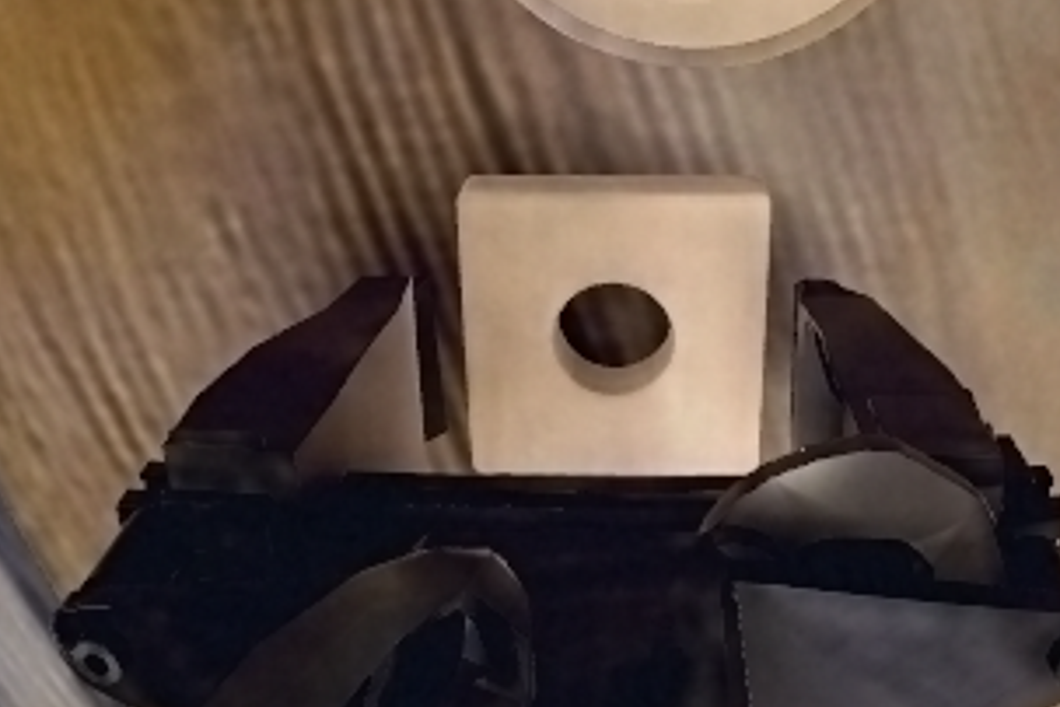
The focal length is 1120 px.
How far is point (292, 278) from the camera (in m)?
0.166
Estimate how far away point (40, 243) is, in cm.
16.4
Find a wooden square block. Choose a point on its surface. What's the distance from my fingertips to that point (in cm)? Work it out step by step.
Where the fingertips would meet: pixel (606, 367), depth ~ 15.3 cm
Wooden square block: pixel (652, 418), depth ~ 16.1 cm
Ahead = object depth - fingertip depth = 16.1 - 15.3 = 0.8 cm
Right of the fingertips ~ 0.6 cm
Down from the fingertips ~ 0.9 cm
Straight-line distance = sqrt(ahead**2 + right**2 + down**2) = sqrt(0.8**2 + 0.6**2 + 0.9**2) = 1.3 cm
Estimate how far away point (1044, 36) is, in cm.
15.3
